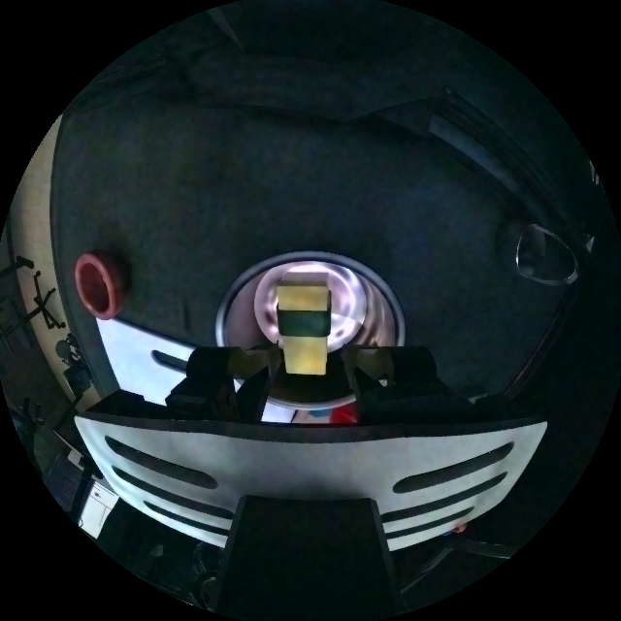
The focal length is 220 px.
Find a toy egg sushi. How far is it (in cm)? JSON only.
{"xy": [303, 329], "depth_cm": 14.2}
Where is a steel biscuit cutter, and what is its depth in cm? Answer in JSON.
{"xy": [511, 241], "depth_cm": 12.3}
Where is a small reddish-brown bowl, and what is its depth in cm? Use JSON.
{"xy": [109, 288], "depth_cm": 13.0}
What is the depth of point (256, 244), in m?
0.15
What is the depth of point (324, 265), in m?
0.16
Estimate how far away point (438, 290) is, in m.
0.17
